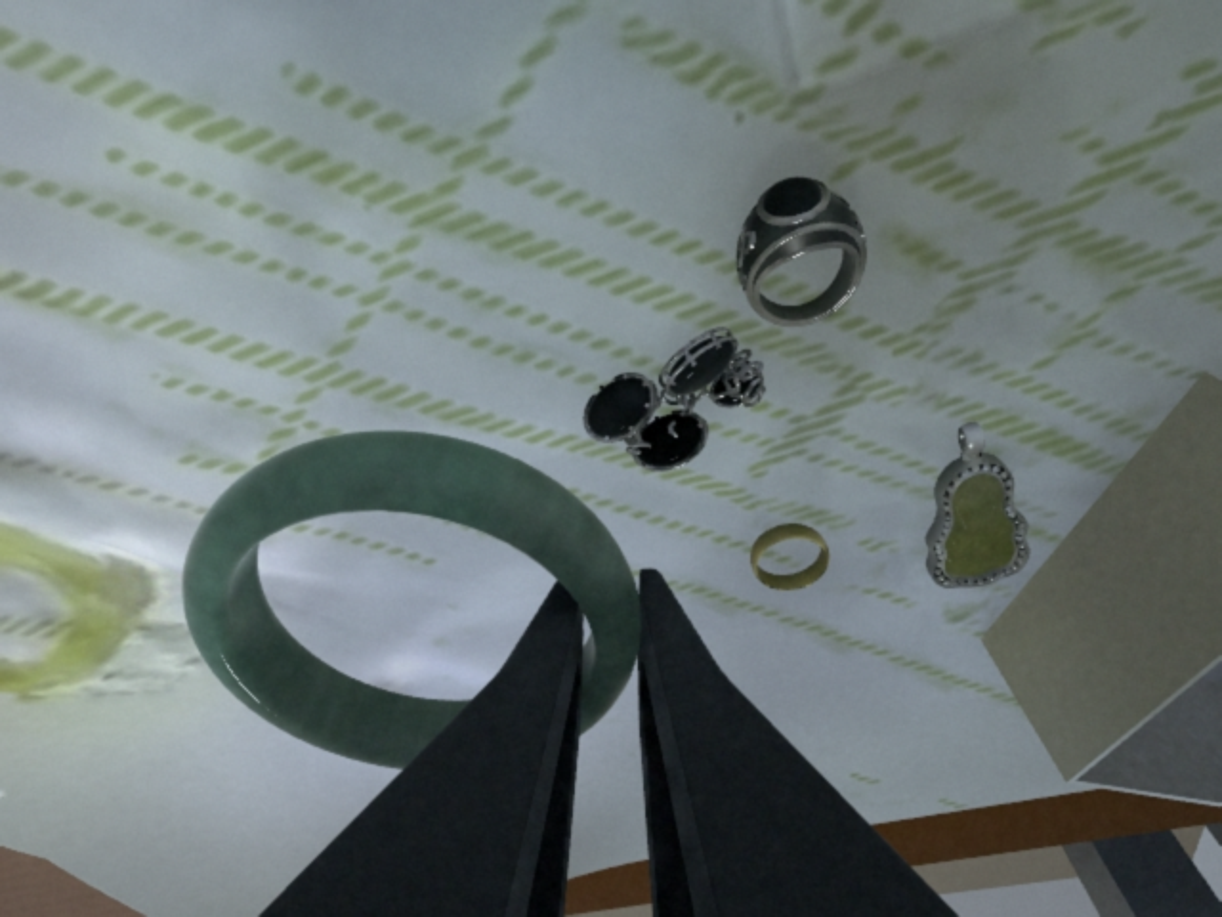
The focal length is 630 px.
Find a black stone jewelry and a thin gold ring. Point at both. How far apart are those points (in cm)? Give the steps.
Black stone jewelry: at (617, 415), depth: about 14.7 cm
Thin gold ring: at (778, 579), depth: about 18.5 cm
Offset across the image: about 6.6 cm
Depth offset = 18.5 - 14.7 = 3.8 cm
Total distance = sqrt(offset across the image^2 + depth offset^2) = sqrt(6.6^2 + 3.8^2) = 7.6 cm
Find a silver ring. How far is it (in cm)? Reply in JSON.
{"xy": [779, 224], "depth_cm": 11.7}
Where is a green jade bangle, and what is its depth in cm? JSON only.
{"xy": [379, 472], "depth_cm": 8.2}
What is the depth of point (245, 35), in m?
0.111
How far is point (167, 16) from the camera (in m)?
0.109
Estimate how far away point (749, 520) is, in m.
0.178
